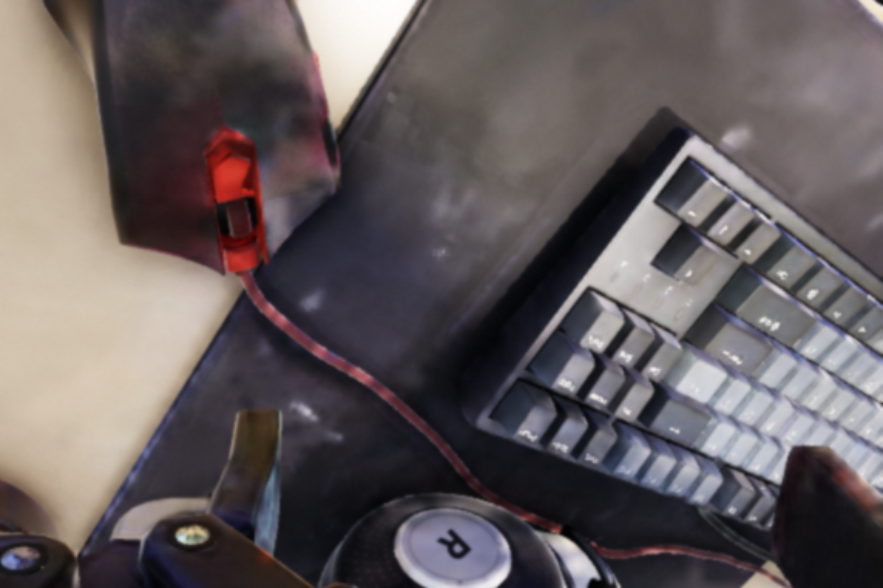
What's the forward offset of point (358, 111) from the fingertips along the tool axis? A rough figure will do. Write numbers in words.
Five inches.
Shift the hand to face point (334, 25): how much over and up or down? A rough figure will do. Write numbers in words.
Left one inch, up three inches.
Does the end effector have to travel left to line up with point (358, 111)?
Yep.
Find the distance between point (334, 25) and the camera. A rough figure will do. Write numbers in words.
Eleven inches.
